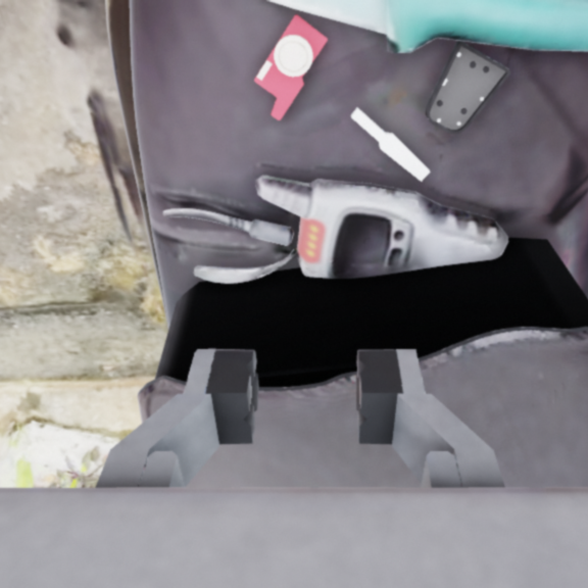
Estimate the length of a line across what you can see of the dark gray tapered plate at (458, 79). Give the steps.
Actual size ≈ 2.7 cm
Edge pixels: (439, 78), (485, 105)
Size in pixels = √((485 - 439)² + (105 - 78)²) = 53 px
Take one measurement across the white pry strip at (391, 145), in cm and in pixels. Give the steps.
Actual size ≈ 5.3 cm
Edge pixels: (355, 109), (424, 178)
Size in pixels = √((424 - 355)² + (178 - 109)²) = 98 px
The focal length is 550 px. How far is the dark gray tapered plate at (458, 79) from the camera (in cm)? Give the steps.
Depth = focal length · actual size / size in pixels = 550 · 2.7 / 53 = 28.0 cm
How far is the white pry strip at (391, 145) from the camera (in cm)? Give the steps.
Depth = focal length · actual size / size in pixels = 550 · 5.3 / 98 = 29.7 cm
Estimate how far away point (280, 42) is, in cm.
25.2
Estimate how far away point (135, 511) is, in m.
0.091
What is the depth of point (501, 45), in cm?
25.0
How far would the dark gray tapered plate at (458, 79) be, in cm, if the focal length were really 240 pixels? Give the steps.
Depth = focal length · actual size / size in pixels = 240 · 2.7 / 53 = 12.2 cm
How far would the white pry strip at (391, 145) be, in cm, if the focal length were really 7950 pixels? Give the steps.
Depth = focal length · actual size / size in pixels = 7950 · 5.3 / 98 = 429.9 cm
